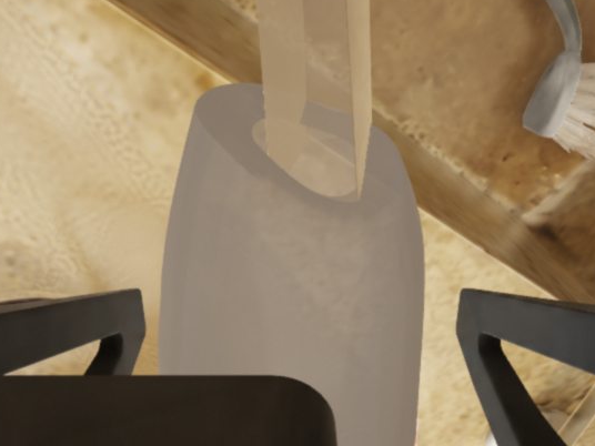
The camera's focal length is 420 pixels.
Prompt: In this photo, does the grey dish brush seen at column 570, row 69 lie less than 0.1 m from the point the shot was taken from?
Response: no

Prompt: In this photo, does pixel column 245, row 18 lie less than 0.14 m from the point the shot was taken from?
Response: no

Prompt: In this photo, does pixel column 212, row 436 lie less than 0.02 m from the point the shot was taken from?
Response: no

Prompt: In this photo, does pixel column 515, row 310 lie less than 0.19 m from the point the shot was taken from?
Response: yes

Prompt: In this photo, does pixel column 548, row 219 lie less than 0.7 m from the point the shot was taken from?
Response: yes

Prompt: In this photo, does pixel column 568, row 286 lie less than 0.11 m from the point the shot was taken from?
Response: no

